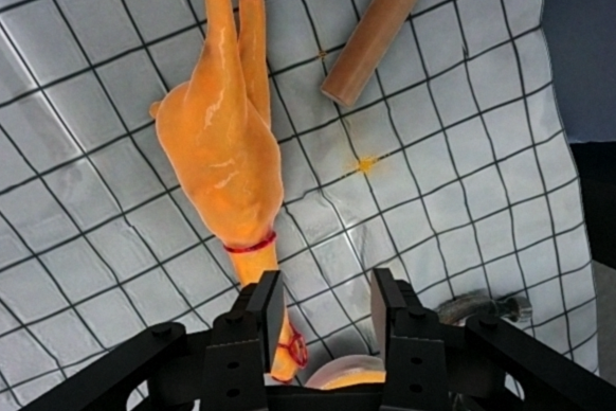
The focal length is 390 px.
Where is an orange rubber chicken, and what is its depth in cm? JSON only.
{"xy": [231, 135], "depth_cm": 23.0}
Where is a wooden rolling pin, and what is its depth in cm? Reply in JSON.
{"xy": [379, 34], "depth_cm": 27.3}
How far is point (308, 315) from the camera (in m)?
0.349
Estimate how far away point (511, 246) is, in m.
0.375
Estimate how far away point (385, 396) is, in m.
0.073
